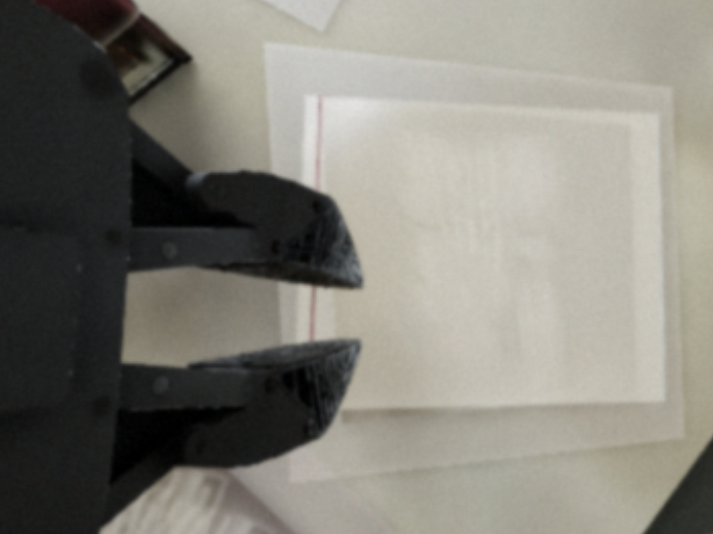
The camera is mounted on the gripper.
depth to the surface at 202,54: 26.7 cm
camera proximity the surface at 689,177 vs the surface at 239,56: The surface at 689,177
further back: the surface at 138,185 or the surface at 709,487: The surface at 709,487
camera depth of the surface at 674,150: 19.7 cm
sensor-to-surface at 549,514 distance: 19.8 cm
